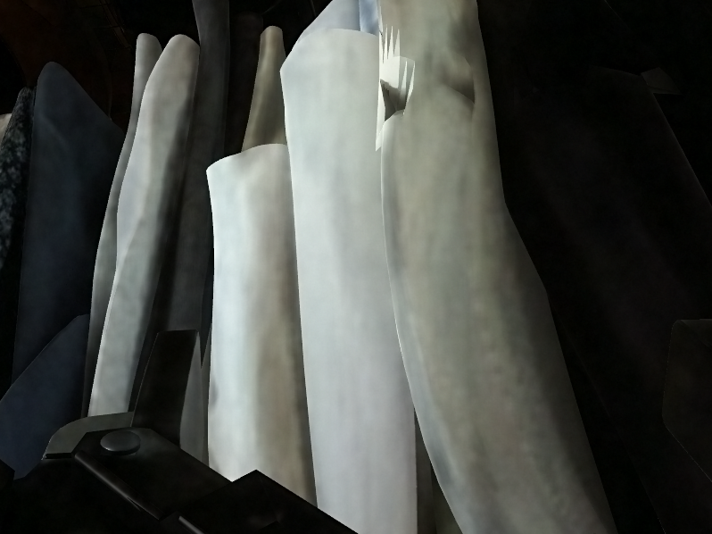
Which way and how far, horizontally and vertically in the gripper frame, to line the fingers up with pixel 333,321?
The in-plane displacement from the gripper axis to pixel 333,321 amounts to 0.007 m to the left and 0.064 m down.
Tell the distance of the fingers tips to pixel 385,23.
Something like 0.166 m.
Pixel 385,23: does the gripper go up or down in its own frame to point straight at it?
To aim directly at pixel 385,23, the end effector must shift, in its own frame, up.
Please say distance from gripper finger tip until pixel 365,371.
0.164 m away.
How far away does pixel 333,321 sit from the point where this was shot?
0.347 m.
